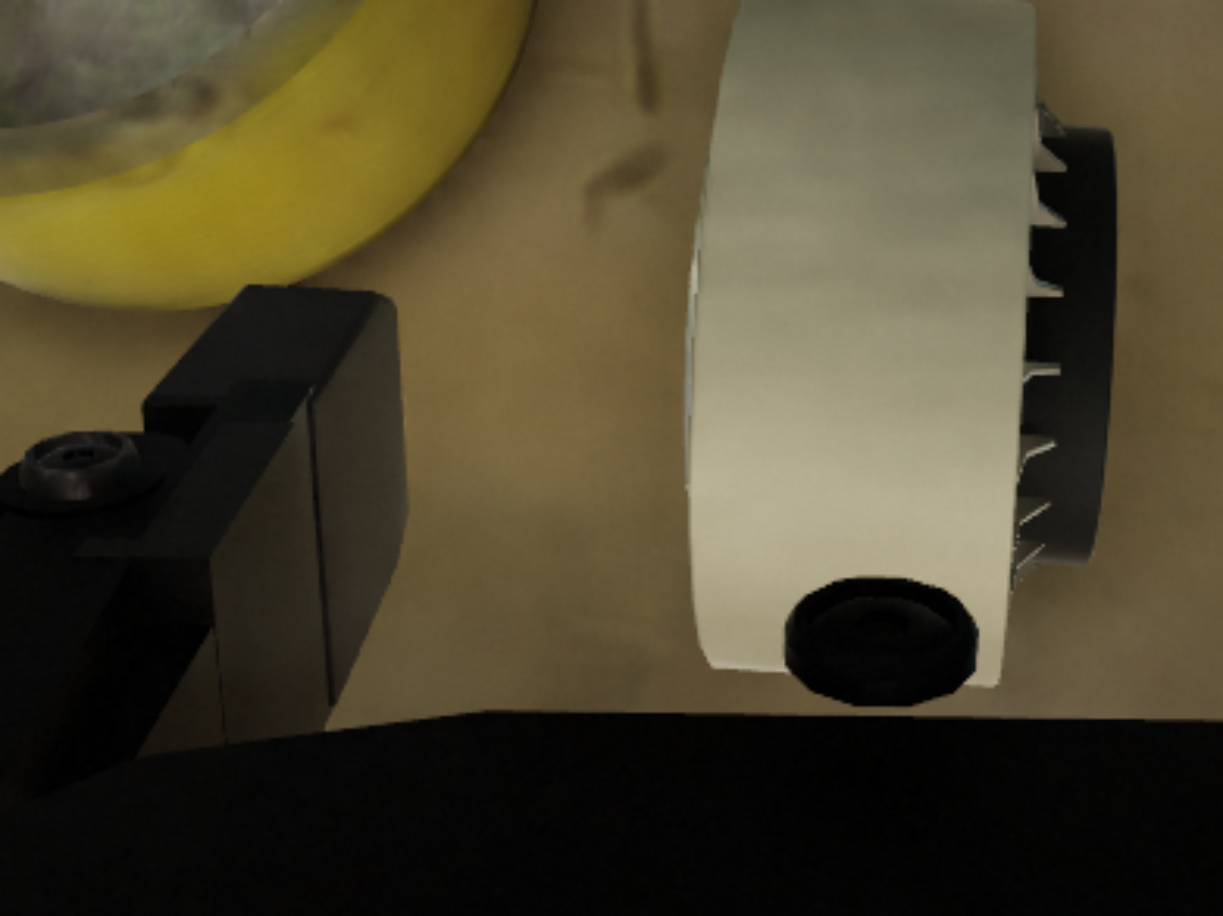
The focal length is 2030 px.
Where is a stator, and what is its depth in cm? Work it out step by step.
Pixel: (986, 301)
Opposite edges: (688, 327), (1113, 349)
Apparent span = √((1113 - 688)² + (349 - 327)²) = 426 px
True span ≈ 3.8 cm
Depth = focal length · true span / apparent span = 2030 · 3.8 / 426 = 18.1 cm
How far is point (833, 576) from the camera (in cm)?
17.4
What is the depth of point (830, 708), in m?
0.224
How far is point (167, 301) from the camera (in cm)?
23.3
